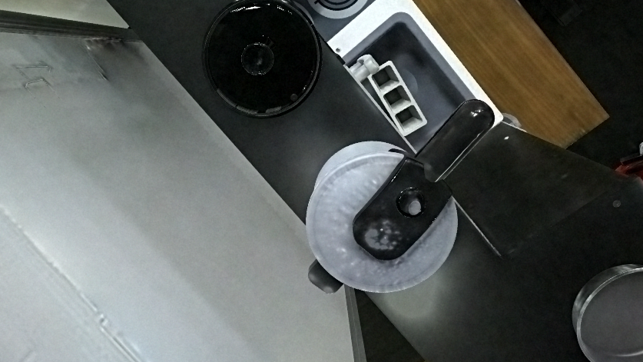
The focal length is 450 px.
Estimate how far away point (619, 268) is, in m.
0.453
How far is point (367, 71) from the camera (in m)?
0.485
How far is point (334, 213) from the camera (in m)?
0.387
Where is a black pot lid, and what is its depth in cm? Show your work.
Pixel: (278, 71)
Opposite edges: (234, 0), (289, 112)
Size in the image = sqrt((289 - 234)**2 + (112 - 0)**2) = 125 px
Real size ~ 12.1 cm
Distance = focal length * real size / size in the image = 450 * 12.1 / 125 = 43.6 cm
